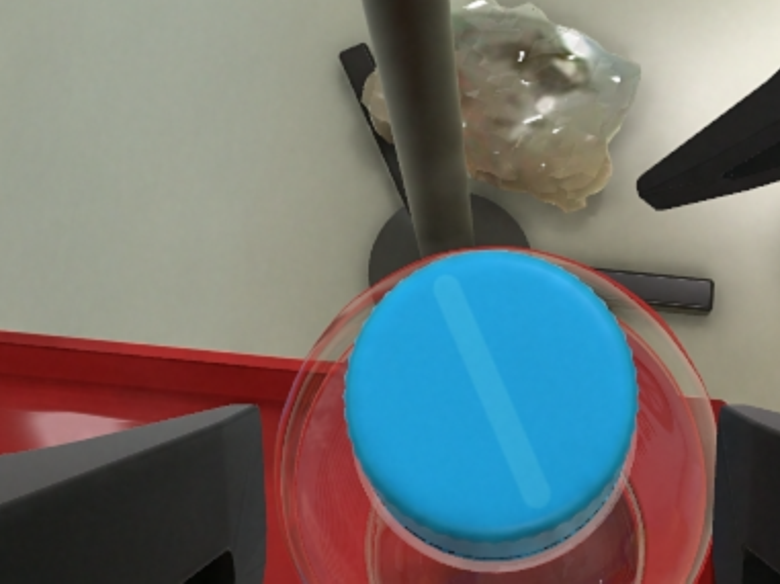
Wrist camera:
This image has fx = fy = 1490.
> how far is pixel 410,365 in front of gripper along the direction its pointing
1.8 cm
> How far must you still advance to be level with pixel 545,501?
1.1 cm
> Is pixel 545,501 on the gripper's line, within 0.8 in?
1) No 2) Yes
2
